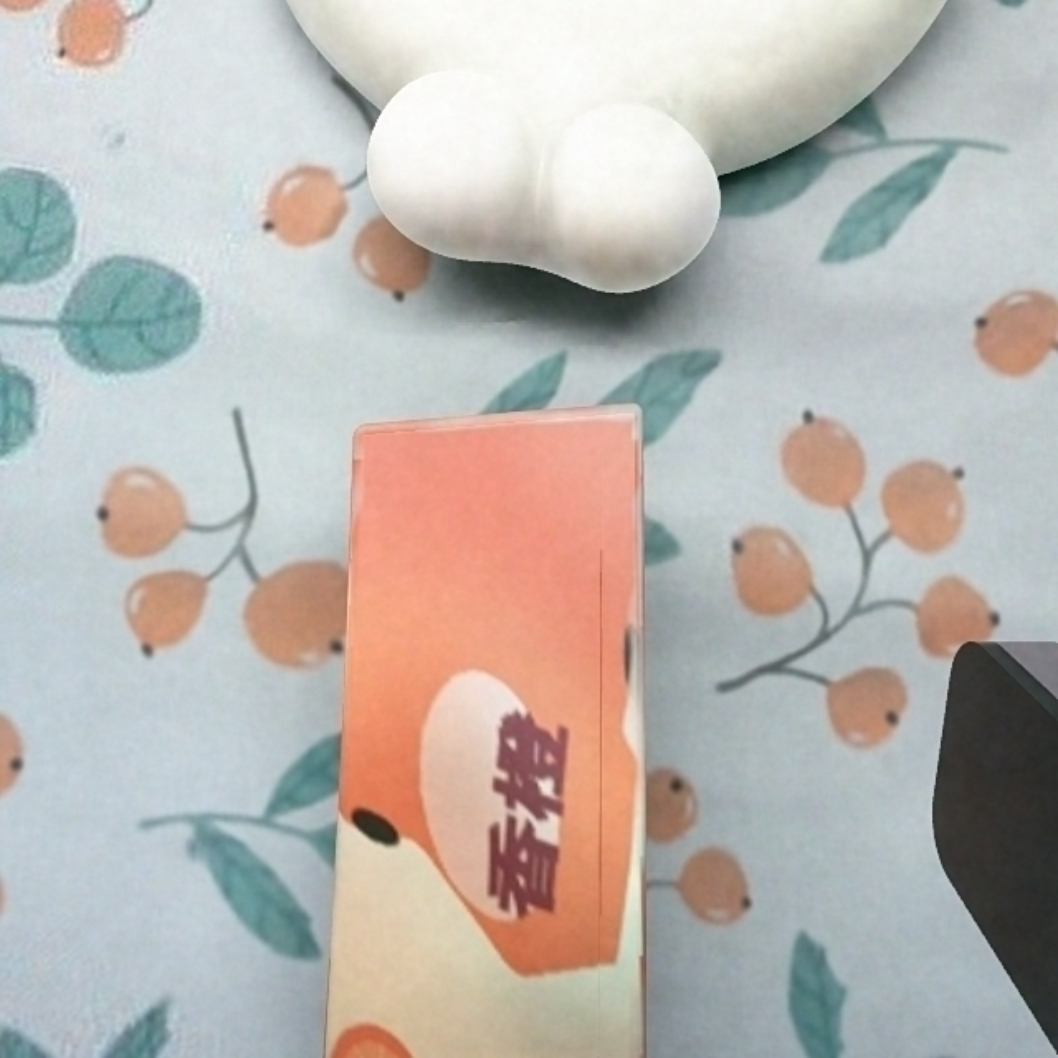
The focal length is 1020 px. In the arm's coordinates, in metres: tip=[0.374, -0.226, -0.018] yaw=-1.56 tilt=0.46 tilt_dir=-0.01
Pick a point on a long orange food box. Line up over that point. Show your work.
Long orange food box: pixel (490, 878)
Going straight down, the gripper lands at: (487, 699)
Error right in the image ~ 0.001 m
Error up in the image ~ -0.027 m
Image right, in the arm's axes = (cos(yaw), sin(yaw)) = (cos(-1.56), sin(-1.56)) = (0.011, -1.000)
Image up, in the arm's axes = (-sin(yaw), cos(yaw)) = (1.000, 0.011)
Move = error right * image right + error up * image up = 0.001 * (0.011, -1.000) + (-0.027) * (1.000, 0.011) = (-0.027, -0.001) m
New position = tip + move = (0.374, -0.226) + (-0.027, -0.001) = (0.347, -0.227) m
Length of the move = sqrt((-0.027)**2 + (-0.001)**2) = 0.027 m
Already lined up (within 0.02 m)? 0.027 >= 0.02, so no
